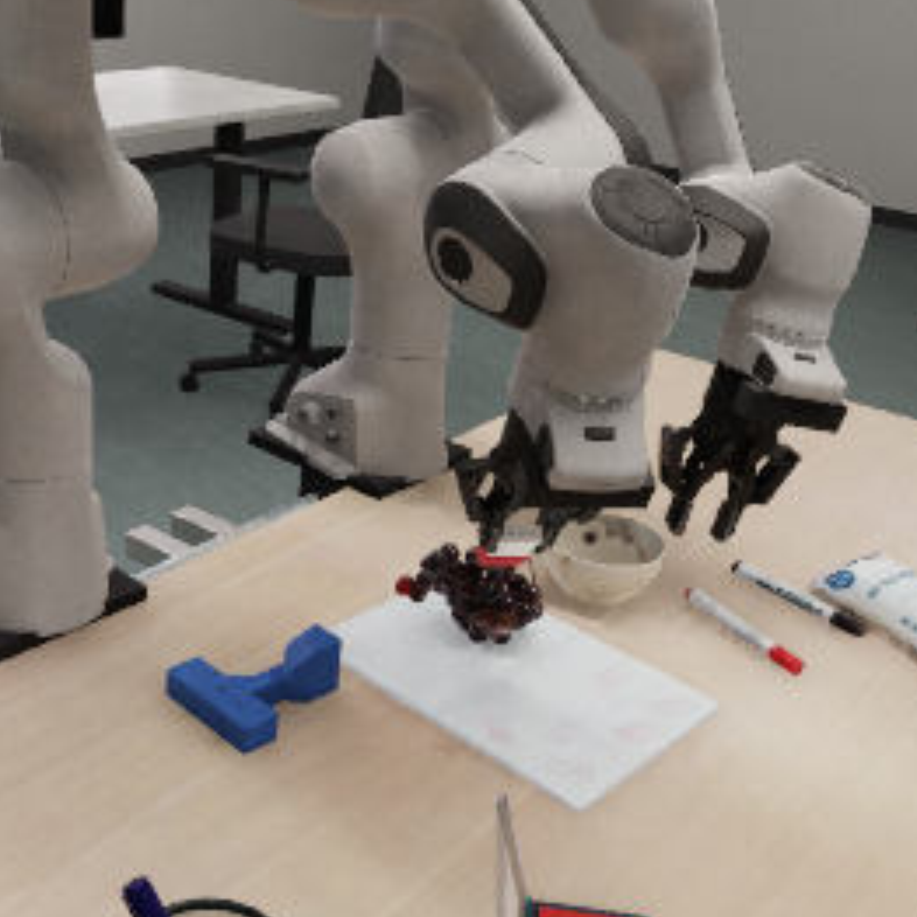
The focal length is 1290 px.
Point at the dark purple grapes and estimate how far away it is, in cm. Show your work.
Location: (467, 596)
Endpoints: (426, 556), (527, 622)
Span in pixels = √((527 − 426)² + (622 − 556)²) = 121 px
Real span ≈ 10.7 cm
Distance from the camera = focal length × real span / span in pixels = 1290 × 10.7 / 121 = 114.1 cm
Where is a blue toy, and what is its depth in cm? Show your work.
Location: (243, 722)
Endpoints: (192, 713), (339, 672)
Span in pixels = √((339 − 192)² + (713 − 672)²) = 153 px
Real span ≈ 12.7 cm
Distance from the camera = focal length × real span / span in pixels = 1290 × 12.7 / 153 = 107.1 cm
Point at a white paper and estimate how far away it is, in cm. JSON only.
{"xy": [544, 677], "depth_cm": 110.5}
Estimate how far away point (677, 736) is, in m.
1.04
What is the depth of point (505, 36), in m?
0.87
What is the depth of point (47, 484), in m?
1.06
